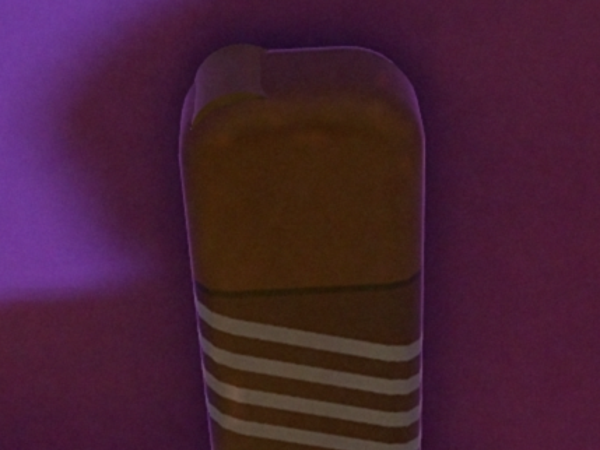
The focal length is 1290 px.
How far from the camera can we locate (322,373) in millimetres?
122

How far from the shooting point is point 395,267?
0.115 m

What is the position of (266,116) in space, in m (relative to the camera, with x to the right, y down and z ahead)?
(-0.003, -0.009, 0.106)

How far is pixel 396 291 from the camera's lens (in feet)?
0.382

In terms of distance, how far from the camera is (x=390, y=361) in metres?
0.121

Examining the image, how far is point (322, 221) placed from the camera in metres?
0.111

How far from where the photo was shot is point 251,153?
107 mm

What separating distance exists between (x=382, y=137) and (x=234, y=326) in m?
0.024

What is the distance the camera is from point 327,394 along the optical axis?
12.3 cm

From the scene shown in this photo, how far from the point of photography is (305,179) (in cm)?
10.9

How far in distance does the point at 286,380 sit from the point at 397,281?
1.5 centimetres

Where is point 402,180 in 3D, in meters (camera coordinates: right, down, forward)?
(0.009, -0.004, 0.110)

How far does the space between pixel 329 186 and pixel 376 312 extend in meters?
0.015
